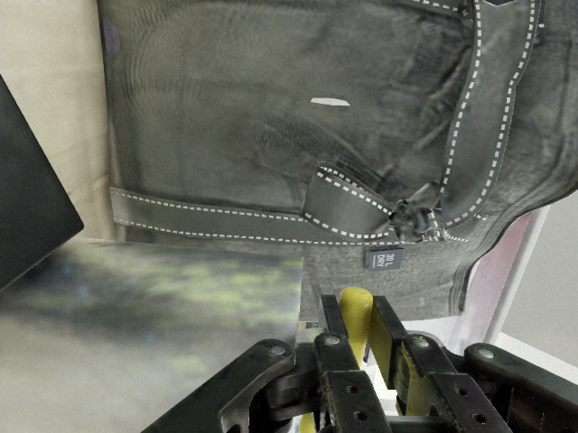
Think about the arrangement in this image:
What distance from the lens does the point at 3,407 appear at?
0.14 m

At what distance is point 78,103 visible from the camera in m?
0.24

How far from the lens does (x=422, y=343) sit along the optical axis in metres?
0.12

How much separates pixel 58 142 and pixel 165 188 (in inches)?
2.83

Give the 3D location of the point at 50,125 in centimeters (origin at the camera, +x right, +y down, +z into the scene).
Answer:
(-13.9, -5.3, 21.3)

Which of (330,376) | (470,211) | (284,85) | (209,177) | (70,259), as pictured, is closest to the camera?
(330,376)

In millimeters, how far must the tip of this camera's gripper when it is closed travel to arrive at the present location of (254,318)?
48

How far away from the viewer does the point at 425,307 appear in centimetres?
32.4

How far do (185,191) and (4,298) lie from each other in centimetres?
13.3

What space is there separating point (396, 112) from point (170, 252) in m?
0.14

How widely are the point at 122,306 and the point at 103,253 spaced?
0.03 metres

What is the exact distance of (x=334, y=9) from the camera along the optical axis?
0.625ft

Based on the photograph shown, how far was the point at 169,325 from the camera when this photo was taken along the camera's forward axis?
143mm

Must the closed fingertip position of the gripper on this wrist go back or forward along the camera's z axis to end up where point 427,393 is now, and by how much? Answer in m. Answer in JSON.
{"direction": "back", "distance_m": 0.069}

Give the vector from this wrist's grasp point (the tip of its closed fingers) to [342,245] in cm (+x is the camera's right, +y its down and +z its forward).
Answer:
(1.0, -2.5, 9.3)

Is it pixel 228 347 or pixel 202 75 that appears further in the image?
pixel 202 75

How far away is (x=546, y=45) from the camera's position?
0.641 ft

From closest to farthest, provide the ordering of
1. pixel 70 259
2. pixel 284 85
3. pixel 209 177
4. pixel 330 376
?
pixel 330 376, pixel 70 259, pixel 284 85, pixel 209 177

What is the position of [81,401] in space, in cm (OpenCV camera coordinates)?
(-7.8, 7.0, 13.9)

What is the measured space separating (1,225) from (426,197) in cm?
18.7

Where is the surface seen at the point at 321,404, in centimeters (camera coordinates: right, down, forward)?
(0.9, 5.2, 10.1)

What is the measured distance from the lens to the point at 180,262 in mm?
167

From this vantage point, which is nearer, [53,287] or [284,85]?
[53,287]

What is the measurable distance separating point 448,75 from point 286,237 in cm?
14.2

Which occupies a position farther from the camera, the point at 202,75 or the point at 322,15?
the point at 202,75

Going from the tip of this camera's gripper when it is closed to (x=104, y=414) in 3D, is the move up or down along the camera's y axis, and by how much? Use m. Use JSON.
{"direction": "down", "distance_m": 0.030}

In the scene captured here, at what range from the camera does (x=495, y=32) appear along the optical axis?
175 mm
